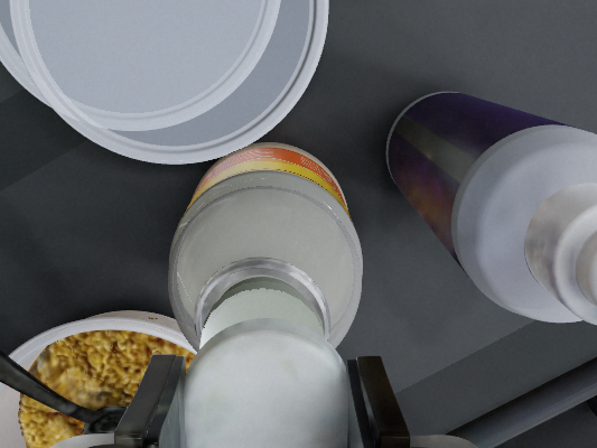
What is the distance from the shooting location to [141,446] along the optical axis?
126mm

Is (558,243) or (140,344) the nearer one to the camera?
(558,243)

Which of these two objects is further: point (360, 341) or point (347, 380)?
point (360, 341)

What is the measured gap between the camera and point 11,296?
340 mm

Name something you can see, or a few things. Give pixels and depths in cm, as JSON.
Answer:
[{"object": "round plastic container", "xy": [158, 327], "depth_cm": 30.1}]

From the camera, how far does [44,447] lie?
1.146ft

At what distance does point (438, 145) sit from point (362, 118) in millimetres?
91

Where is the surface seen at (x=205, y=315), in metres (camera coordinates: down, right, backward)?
(0.024, -0.024, -0.209)

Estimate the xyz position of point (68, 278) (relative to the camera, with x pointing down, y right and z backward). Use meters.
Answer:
(0.023, -0.097, -0.338)

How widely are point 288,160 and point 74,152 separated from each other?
0.098 meters

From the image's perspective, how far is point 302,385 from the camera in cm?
15.4

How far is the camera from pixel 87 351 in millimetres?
337

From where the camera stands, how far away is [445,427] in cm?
35.7

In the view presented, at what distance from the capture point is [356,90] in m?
0.324

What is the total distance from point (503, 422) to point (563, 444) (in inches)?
24.33

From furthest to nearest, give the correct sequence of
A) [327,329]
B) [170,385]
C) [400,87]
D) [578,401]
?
[578,401] > [400,87] > [327,329] > [170,385]

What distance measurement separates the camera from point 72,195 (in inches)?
13.01

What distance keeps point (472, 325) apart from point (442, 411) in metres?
0.041
